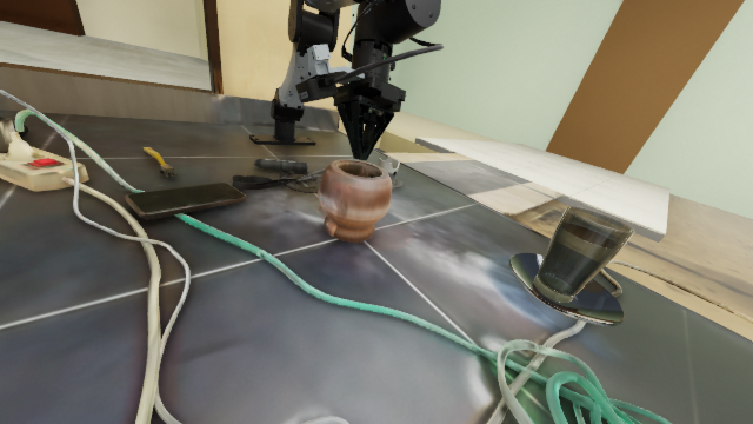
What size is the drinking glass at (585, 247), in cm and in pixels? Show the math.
Actual span ≈ 14.2 cm
Edge pixels: (556, 301), (603, 214)
Span in pixels = √((603 − 556)² + (301 − 214)²) = 99 px
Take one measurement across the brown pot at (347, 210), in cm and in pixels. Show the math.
Actual span ≈ 11.2 cm
Edge pixels: (317, 194), (389, 208)
Span in pixels = √((389 − 317)² + (208 − 194)²) = 73 px
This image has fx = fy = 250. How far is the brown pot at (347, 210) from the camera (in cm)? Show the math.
Depth = focal length × actual span ÷ span in pixels = 250 × 11.2 ÷ 73 = 38.4 cm
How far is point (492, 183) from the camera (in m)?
1.29
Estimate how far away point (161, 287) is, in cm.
25.6
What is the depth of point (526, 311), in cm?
33.7
